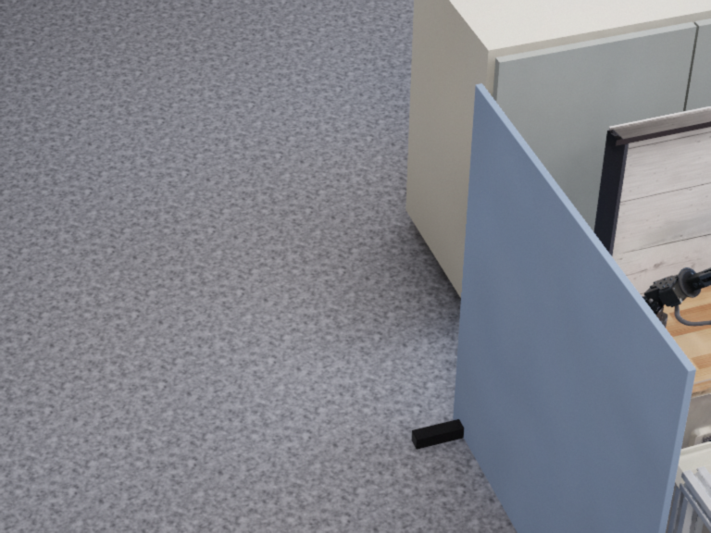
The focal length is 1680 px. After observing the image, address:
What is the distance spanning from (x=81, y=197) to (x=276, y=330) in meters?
0.698

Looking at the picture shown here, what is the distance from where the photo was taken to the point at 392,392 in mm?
3603

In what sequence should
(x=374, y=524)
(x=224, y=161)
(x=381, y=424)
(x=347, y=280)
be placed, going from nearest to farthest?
(x=374, y=524)
(x=381, y=424)
(x=347, y=280)
(x=224, y=161)

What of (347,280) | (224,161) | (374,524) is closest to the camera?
(374,524)

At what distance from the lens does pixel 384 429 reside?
3.515m

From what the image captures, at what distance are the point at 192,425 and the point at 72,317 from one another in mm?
450

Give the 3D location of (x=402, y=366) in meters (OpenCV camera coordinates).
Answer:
(0.102, 0.219, 3.668)

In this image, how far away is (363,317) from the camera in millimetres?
3794

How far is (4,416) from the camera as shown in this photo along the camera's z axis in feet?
11.585

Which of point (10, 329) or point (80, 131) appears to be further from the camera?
point (80, 131)

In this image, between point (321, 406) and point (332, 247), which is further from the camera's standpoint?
point (332, 247)

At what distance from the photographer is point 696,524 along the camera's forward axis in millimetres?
2747

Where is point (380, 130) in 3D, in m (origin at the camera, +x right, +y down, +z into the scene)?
(0.066, -0.356, 4.380)

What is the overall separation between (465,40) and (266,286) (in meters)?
0.798

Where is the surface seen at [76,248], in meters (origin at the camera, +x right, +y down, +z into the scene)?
(-0.660, -0.043, 3.978)

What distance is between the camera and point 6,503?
3.339 m

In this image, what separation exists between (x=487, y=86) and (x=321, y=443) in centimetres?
80.8

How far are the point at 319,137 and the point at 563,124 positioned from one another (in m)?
1.033

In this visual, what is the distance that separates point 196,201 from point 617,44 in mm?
1218

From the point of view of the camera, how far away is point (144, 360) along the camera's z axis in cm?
367.4

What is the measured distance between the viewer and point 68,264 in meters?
3.931

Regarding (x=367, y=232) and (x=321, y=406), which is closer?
(x=321, y=406)

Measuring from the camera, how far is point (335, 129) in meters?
4.381
